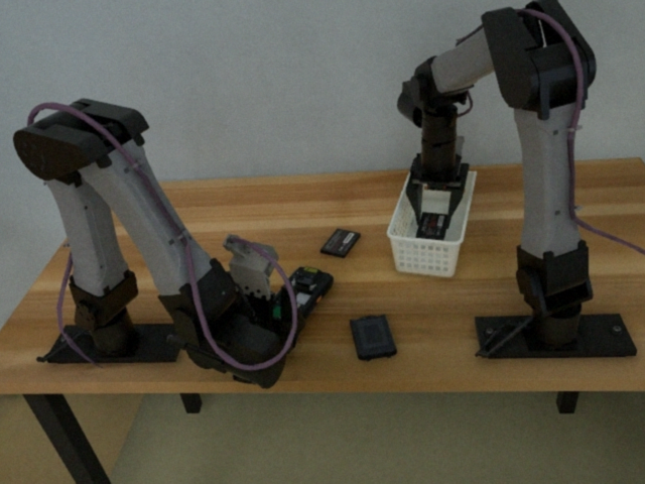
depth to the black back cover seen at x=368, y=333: 0.90m
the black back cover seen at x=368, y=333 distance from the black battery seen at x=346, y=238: 0.25m
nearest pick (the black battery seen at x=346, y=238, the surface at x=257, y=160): the black battery seen at x=346, y=238
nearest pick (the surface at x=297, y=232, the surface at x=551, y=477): the surface at x=297, y=232
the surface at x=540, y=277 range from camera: 0.78m
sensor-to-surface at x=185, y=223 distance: 1.21m
